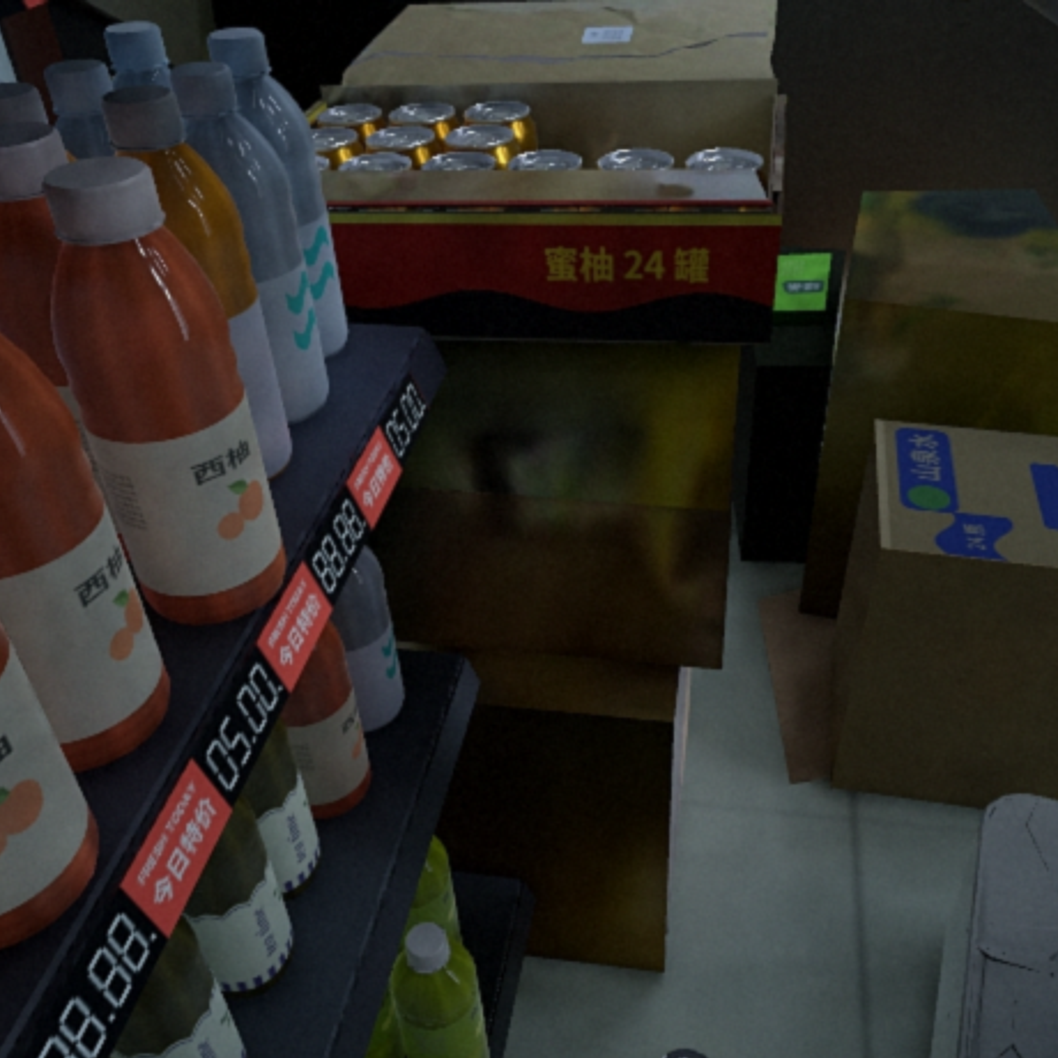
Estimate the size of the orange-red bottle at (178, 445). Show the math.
Physical span ≈ 19.8 cm
Endpoints: (82, 158), (236, 618)
Span in pixels = sqrt((236 - 82)^2 + (618 - 158)^2) = 485 px
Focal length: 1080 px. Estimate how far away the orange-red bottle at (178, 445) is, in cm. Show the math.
Distance = focal length * physical span / span in pixels = 1080 * 19.8 / 485 = 44.1 cm
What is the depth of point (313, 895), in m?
0.727
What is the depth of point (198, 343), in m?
0.421
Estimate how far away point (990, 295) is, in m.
1.318
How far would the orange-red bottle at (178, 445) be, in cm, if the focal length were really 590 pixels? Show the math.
Distance = focal length * physical span / span in pixels = 590 * 19.8 / 485 = 24.1 cm
